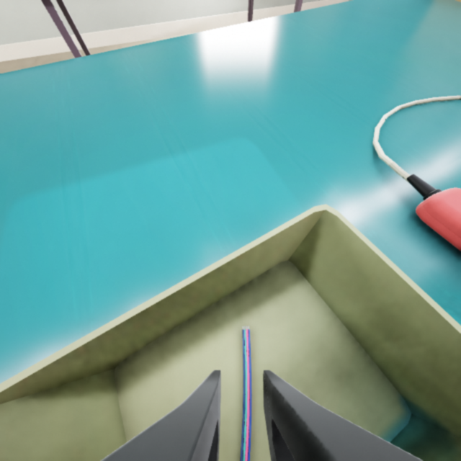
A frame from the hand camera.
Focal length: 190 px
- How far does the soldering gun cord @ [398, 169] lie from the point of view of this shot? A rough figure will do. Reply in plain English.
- The camera is separated from the soldering gun cord @ [398, 169] by 0.18m.
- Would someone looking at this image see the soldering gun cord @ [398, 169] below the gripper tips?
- No.
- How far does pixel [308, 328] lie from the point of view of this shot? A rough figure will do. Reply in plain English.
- The camera is separated from pixel [308, 328] by 0.13m.
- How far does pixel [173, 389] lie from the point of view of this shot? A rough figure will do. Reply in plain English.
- The camera is separated from pixel [173, 389] by 0.12m.
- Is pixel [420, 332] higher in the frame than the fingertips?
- Yes.
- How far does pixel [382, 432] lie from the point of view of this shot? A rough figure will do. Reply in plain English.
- The camera is separated from pixel [382, 432] by 0.10m.
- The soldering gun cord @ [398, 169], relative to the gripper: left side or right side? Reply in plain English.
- Aligning the TCP with the soldering gun cord @ [398, 169] requires a shift to the right.
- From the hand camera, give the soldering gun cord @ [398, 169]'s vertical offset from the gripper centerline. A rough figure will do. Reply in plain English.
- In the end effector frame, the vertical misalignment between the approach axis and the soldering gun cord @ [398, 169] is 0.13m up.
